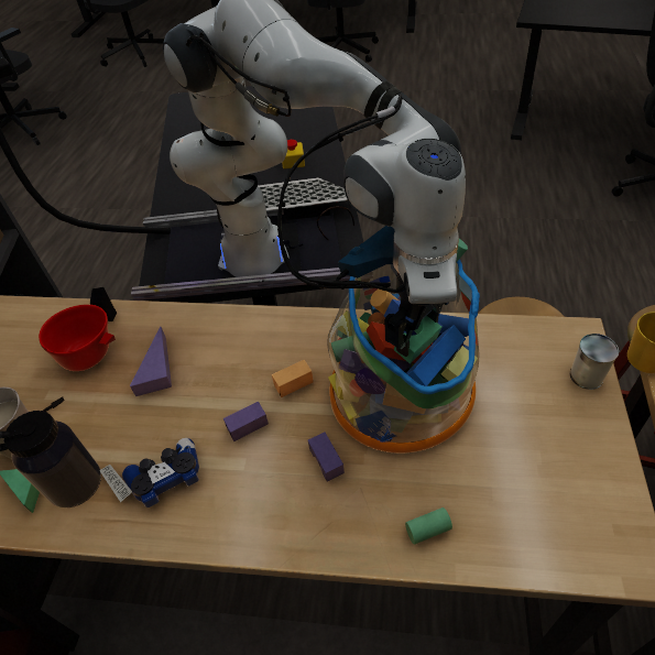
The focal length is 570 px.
The silver can seen at (588, 375) has a depth from the camera of 110.4cm.
The distance from the camera to the yellow cup seen at (654, 347) is 107.8cm.
Of the pair the dark water bottle seen at (74, 478) and the purple triangle block seen at (156, 361), the one farther out is the purple triangle block.
The camera depth at the green arch block seen at (423, 339) is 91.0cm.
From the camera's viewpoint, the farther of the spot at (309, 207) and the spot at (379, 297) is the spot at (309, 207).
